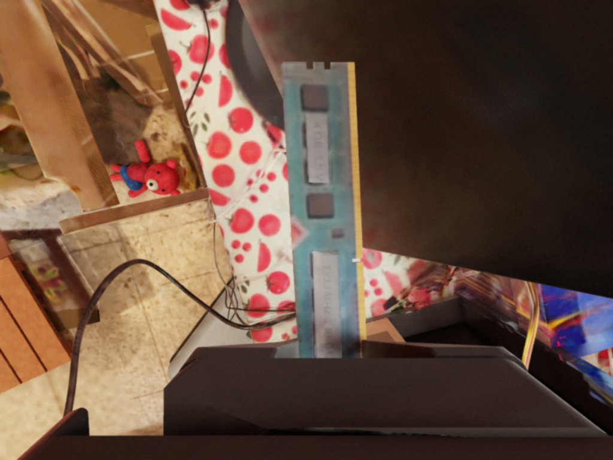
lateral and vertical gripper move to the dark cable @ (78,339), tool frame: Left 10.8 inches, down 3.7 inches.
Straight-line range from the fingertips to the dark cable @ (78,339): 14.9 inches.
